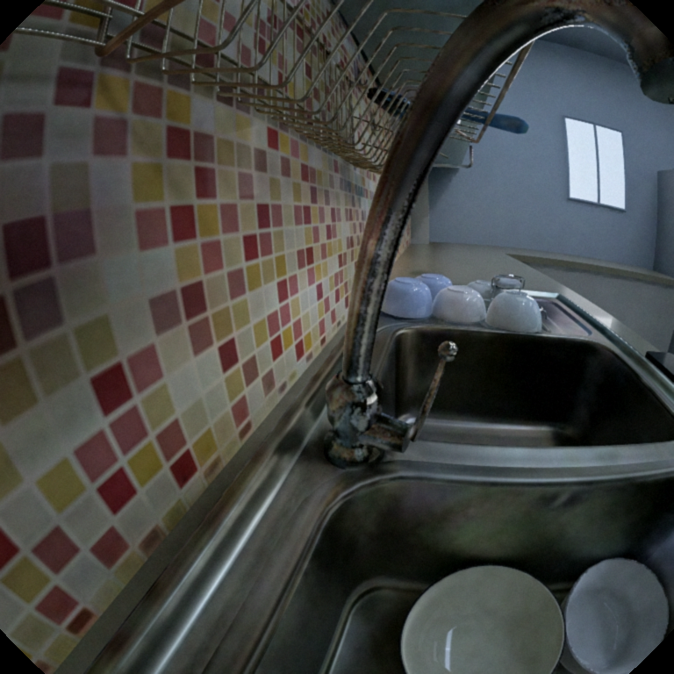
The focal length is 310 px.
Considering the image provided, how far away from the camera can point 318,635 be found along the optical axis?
0.162 meters

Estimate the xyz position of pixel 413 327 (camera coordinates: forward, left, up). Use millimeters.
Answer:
(494, -126, 15)

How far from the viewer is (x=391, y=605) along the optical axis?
241 mm

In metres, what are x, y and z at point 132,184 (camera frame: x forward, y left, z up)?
(0.120, 0.106, 0.079)

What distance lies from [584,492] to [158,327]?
324mm

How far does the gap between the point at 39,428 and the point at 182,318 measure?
0.354 ft

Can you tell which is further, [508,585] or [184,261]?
[508,585]

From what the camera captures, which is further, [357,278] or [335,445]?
[335,445]

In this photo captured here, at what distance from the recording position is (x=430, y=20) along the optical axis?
34.8 centimetres

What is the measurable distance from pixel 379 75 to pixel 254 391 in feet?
2.875

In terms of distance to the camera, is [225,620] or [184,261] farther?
[184,261]

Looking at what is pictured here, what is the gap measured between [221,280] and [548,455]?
29.4cm

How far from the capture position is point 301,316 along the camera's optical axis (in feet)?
1.138

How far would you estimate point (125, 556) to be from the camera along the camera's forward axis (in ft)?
0.377

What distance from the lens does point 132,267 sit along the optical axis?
131 millimetres

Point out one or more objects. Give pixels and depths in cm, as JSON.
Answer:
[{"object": "tarnished tap spout", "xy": [393, 211], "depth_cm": 12.2}, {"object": "pale pink bowl", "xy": [451, 300], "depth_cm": 53.7}, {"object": "white bowl", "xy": [507, 304], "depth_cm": 46.0}, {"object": "periwinkle blue bowl", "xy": [411, 295], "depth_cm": 54.5}, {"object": "metal wire dish rack", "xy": [329, 60], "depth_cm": 12.7}, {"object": "tarnished metal tap", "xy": [350, 408], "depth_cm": 20.4}]

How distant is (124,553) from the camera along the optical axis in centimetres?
11.4

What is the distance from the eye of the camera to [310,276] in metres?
0.363
